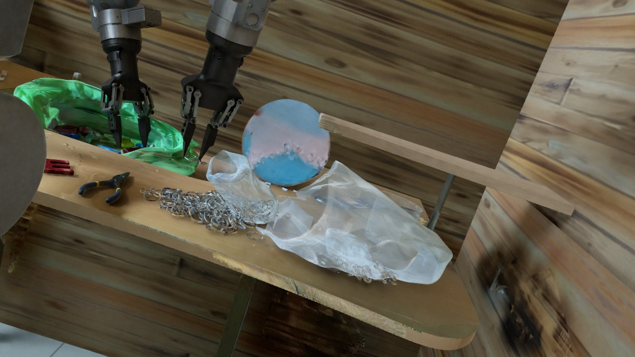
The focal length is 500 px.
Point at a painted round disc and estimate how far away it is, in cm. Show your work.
Location: (301, 148)
Edge pixels: (265, 104), (306, 181)
Span in pixels = √((306 - 265)² + (181 - 104)²) = 87 px
Actual span ≈ 17.2 cm
Depth = focal length × actual span / span in pixels = 500 × 17.2 / 87 = 98.9 cm
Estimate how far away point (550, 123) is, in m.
1.057
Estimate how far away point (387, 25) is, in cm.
120.4
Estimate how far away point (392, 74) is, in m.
1.232
